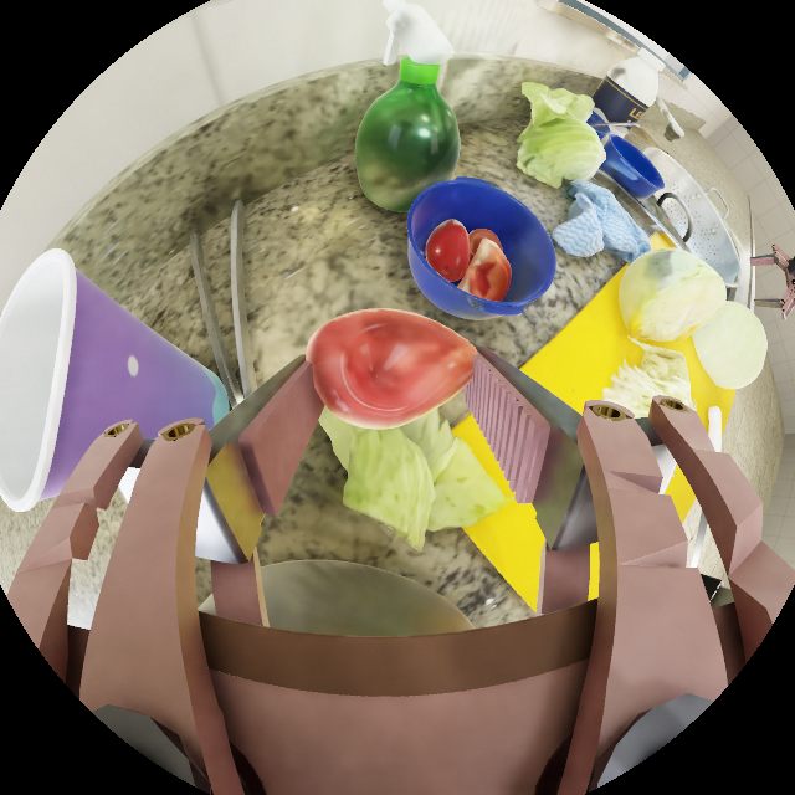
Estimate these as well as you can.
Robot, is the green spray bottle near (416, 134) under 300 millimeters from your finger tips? yep
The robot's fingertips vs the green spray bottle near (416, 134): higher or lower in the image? lower
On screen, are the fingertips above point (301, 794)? yep
